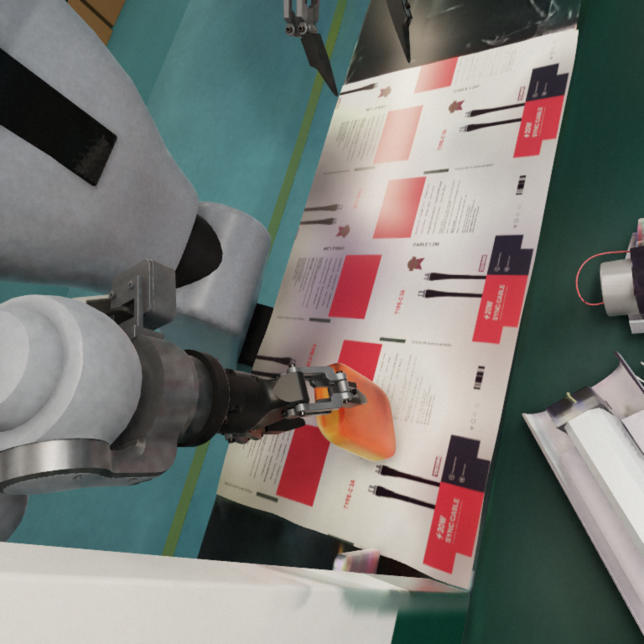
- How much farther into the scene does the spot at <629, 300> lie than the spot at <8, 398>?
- approx. 226 mm
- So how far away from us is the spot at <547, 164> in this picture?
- approx. 650 mm
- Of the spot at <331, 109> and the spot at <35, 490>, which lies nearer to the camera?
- the spot at <35, 490>
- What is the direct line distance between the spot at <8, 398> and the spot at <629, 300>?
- approx. 475 mm
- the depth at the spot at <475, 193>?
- approx. 691 mm
